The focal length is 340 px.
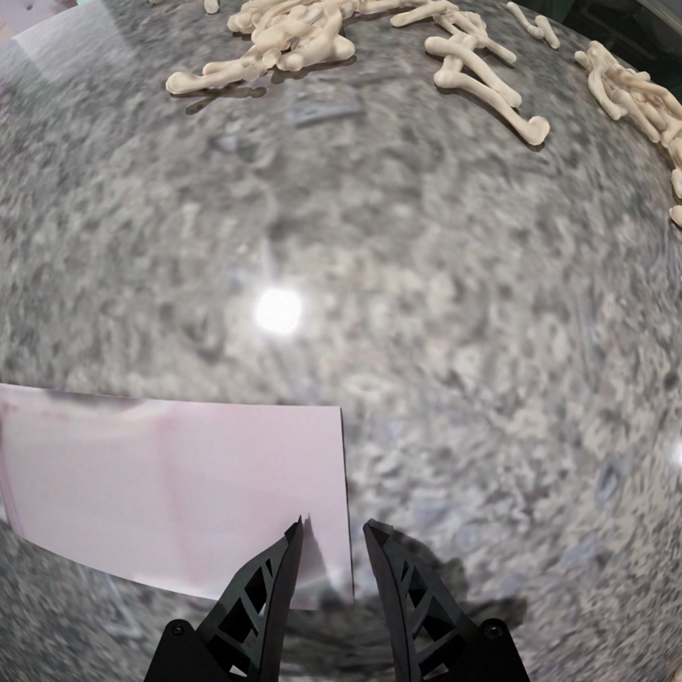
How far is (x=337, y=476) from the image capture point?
0.13 meters

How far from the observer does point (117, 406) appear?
0.447 ft

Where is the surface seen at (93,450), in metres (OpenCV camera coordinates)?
(-0.124, 0.055, 0.132)

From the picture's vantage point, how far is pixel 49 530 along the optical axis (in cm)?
12.4

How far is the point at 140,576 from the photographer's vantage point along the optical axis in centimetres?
12.3

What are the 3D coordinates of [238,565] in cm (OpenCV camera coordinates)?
(-4.7, 10.2, 12.6)

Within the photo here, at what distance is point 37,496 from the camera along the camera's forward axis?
0.13 metres

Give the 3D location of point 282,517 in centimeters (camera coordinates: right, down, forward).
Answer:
(-2.5, 7.5, 13.0)

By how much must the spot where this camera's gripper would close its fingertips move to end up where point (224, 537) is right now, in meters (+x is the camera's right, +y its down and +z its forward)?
(-0.053, 0.012, 0.004)

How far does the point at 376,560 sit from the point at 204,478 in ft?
0.26

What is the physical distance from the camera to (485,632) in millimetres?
55

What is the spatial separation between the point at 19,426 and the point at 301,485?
0.17m

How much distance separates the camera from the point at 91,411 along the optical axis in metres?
0.14

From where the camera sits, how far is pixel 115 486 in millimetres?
130

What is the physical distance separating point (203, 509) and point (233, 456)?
3.0 centimetres

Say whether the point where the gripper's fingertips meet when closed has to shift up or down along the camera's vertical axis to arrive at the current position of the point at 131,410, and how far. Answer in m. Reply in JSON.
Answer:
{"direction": "up", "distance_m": 0.044}

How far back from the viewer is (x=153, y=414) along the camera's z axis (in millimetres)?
136

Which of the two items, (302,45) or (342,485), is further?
(302,45)

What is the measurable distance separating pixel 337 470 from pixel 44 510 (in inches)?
6.97

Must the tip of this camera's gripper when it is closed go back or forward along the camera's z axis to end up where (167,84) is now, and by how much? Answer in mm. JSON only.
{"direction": "forward", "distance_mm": 36}

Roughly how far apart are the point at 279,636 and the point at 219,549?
65mm

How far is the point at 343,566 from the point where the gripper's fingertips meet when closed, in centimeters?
2.3

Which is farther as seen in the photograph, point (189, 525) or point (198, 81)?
point (198, 81)

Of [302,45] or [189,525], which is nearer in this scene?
[189,525]

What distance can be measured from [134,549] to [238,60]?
0.29 meters
